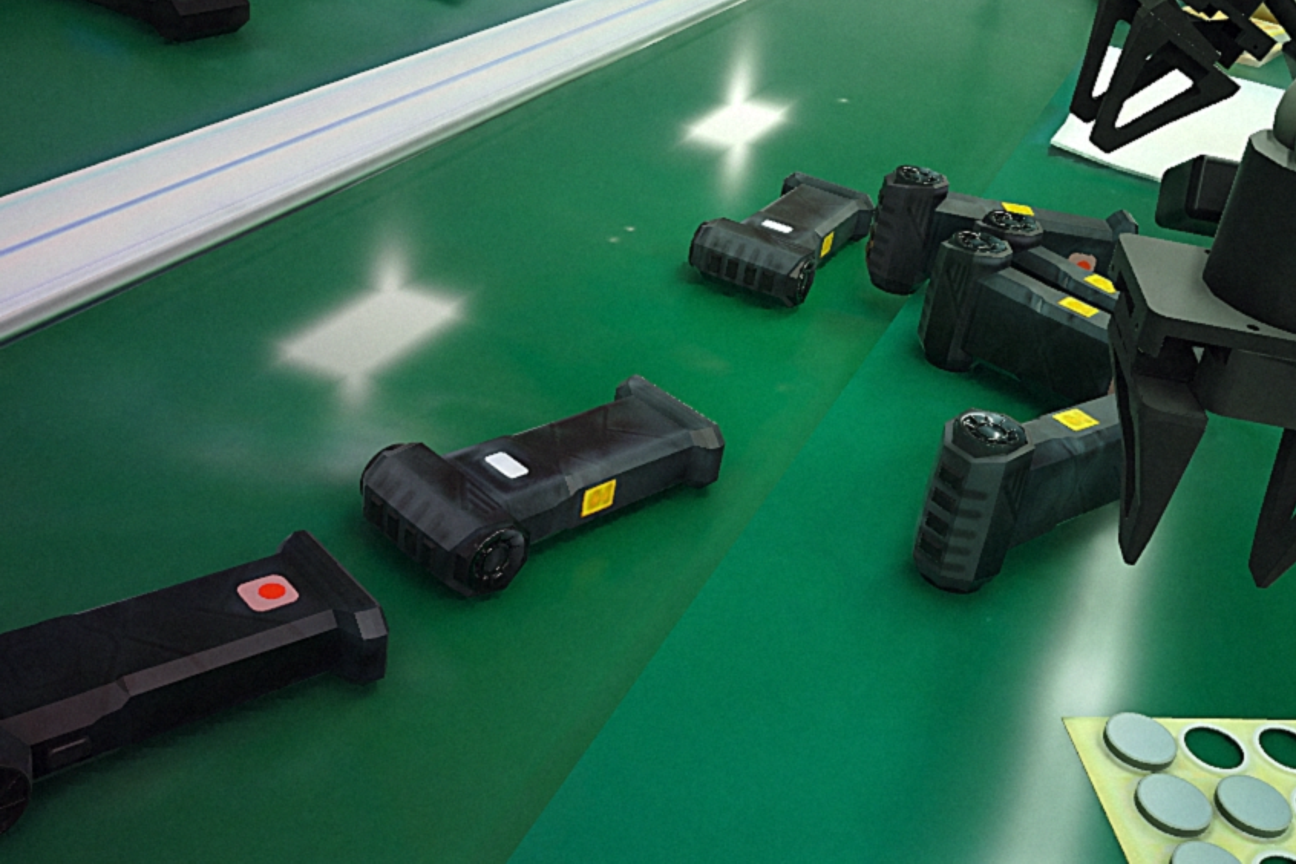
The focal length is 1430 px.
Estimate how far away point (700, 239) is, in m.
0.853
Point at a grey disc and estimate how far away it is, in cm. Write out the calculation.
Location: (1148, 740)
Endpoints: (1106, 724), (1174, 759)
Size in the image = √((1174 − 1106)² + (759 − 724)²) = 76 px
Physical size ≈ 2.7 cm
Depth = focal length × physical size ÷ size in the image = 1430 × 2.7 ÷ 76 = 50.8 cm
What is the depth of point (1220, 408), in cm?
42.2
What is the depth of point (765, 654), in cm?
53.9
